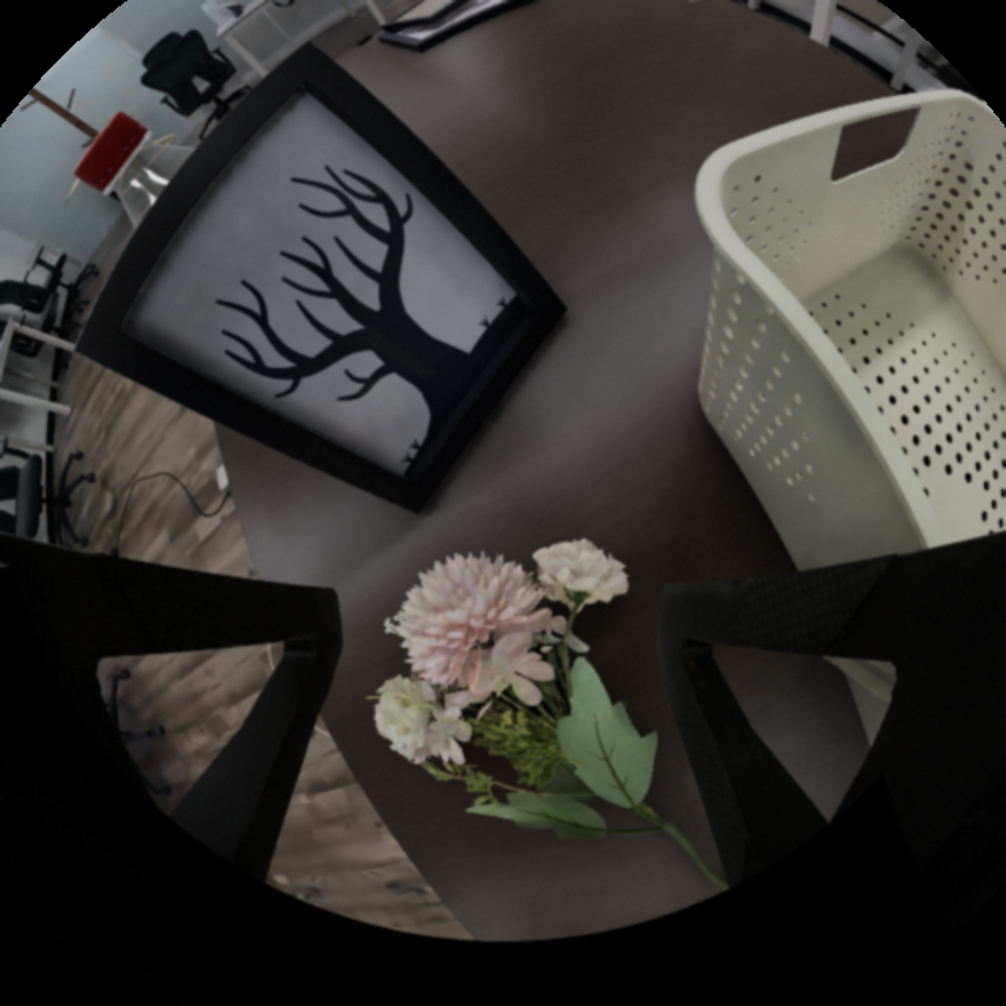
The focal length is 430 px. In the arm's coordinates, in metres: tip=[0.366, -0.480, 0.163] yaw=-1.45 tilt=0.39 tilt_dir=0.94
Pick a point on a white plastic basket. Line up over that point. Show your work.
White plastic basket: at (764, 343)
Spot straight below the gripper: (564, 583)
Offset right in the picture ~ 0.071 m
Offset up in the picture ~ 0.073 m
Picture right, in the arm's axes = (cos(yaw), sin(yaw)) = (cos(-1.45), sin(-1.45)) = (0.121, -0.993)
Picture up, in the arm's axes = (-sin(yaw), cos(yaw)) = (0.993, 0.121)
Move = offset right * picture right + offset up * picture up = 0.071 * (0.121, -0.993) + 0.073 * (0.993, 0.121) = (0.081, -0.062) m
New position = tip + move = (0.366, -0.480) + (0.081, -0.062) = (0.447, -0.542) m
Length of the move = sqrt(0.081**2 + (-0.062)**2) = 0.102 m
Lined up already (within 0.02 m)? 0.102 >= 0.02, so no
